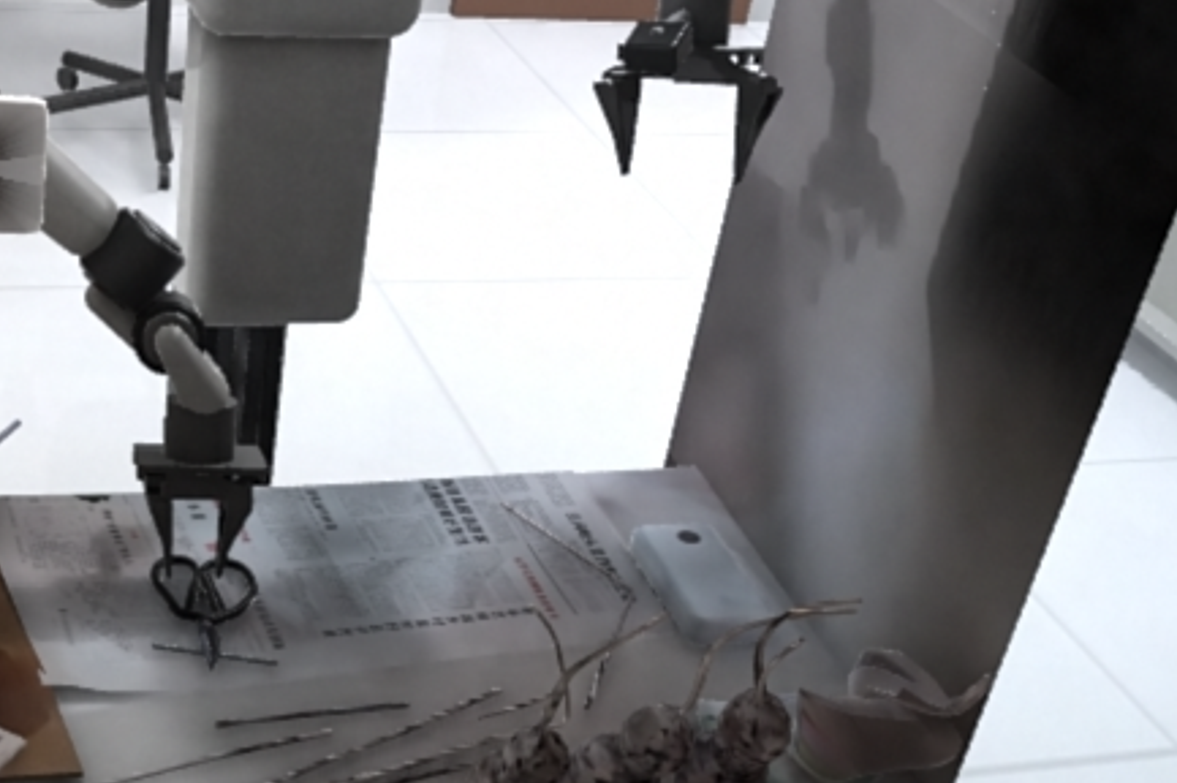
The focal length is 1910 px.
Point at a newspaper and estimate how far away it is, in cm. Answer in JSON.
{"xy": [316, 545], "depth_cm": 163.4}
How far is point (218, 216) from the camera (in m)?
1.704
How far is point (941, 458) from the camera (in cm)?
141.2
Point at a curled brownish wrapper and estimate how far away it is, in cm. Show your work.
Location: (884, 735)
Endpoints: (796, 706), (959, 731)
Apparent span = √((959 - 796)² + (731 - 706)²) = 165 px
True span ≈ 11.8 cm
Depth = focal length · true span / apparent span = 1910 · 11.8 / 165 = 136.6 cm
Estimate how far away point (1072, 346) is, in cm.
125.5
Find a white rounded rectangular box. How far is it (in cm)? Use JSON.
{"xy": [708, 566], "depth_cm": 163.1}
